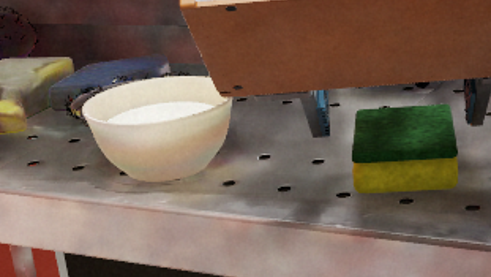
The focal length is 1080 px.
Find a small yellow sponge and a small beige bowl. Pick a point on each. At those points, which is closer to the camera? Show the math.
Small yellow sponge: pixel (5, 111), depth ≈ 74.4 cm
Small beige bowl: pixel (155, 154), depth ≈ 61.0 cm
Depths: 61.0 < 74.4
Answer: small beige bowl
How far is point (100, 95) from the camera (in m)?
0.658
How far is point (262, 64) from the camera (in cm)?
45.1
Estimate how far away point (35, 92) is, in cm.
78.0
